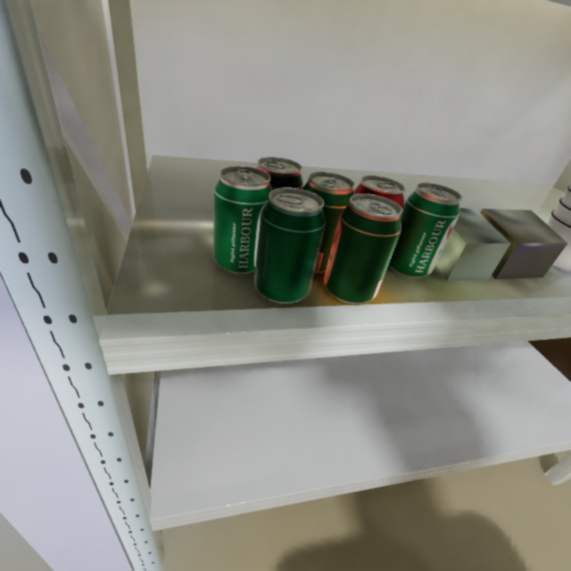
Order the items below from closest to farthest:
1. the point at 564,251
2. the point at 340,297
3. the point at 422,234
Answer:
the point at 340,297 < the point at 422,234 < the point at 564,251

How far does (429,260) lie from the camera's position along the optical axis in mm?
432

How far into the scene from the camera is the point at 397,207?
0.351 m

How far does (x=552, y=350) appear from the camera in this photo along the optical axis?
1.088 meters

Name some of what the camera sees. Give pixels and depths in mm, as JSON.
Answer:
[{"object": "can", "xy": [275, 266], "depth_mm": 337}]

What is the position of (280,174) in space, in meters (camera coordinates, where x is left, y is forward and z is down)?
(0.006, 0.389, -0.129)

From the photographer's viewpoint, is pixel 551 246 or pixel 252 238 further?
pixel 551 246

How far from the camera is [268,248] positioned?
1.089 ft

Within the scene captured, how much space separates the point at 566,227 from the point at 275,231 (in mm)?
477

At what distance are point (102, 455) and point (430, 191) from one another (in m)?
0.513

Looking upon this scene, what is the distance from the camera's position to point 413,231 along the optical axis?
0.416 metres

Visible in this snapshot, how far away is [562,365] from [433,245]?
101.0 centimetres

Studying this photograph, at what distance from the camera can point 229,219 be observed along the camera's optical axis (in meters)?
0.357

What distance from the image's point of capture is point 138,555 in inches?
24.28

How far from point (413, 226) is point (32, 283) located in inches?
15.36

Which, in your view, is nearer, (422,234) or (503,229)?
(422,234)

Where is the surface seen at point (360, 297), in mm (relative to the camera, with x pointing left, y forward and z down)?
(-85, 375, 14)

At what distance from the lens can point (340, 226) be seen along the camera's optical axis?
351 millimetres
